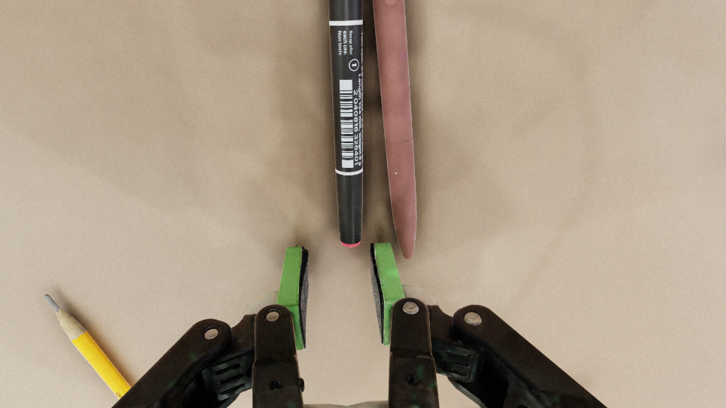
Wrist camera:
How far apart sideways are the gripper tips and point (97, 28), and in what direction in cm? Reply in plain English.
8.0 cm left, more or less.
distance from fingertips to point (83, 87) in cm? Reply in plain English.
11.8 cm from the fingertips.
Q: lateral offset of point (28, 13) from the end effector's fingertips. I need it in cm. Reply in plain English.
10.1 cm left.
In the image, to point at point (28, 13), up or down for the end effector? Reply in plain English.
Nudge it up.
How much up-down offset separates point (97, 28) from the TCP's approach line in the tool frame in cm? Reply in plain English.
9.4 cm up.
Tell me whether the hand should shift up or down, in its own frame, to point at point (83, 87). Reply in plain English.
Shift up.
